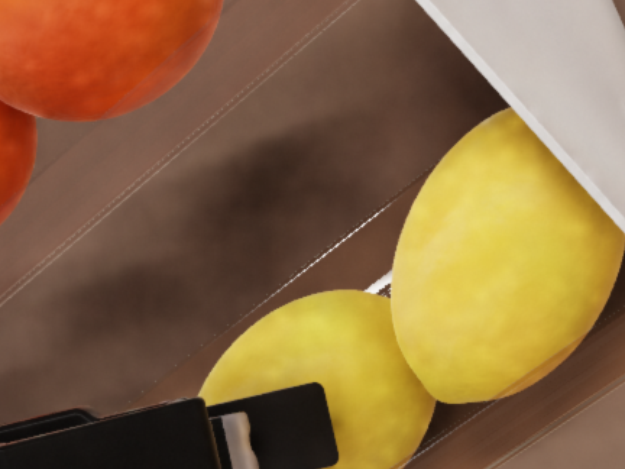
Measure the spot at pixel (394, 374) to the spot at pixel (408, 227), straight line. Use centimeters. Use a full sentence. The distance from the spot at pixel (394, 374) to the spot at pixel (408, 227) is 4.5 cm.
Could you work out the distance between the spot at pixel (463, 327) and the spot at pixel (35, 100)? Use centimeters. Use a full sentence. Measured point to point, the spot at pixel (463, 327) and the spot at pixel (35, 100) are 12.4 cm apart.
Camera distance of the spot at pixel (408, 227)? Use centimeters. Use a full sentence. The camera sees the spot at pixel (408, 227) at a depth of 55.9 cm.
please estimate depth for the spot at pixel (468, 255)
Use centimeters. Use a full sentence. In this image, the depth of the spot at pixel (468, 255) is roughly 54.1 cm.
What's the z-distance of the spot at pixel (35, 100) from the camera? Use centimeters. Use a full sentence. From the lens, the spot at pixel (35, 100) is about 54.3 cm away.
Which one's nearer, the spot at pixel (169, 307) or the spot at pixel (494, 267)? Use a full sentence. Between the spot at pixel (169, 307) and the spot at pixel (494, 267), the one more in the foreground is the spot at pixel (494, 267).
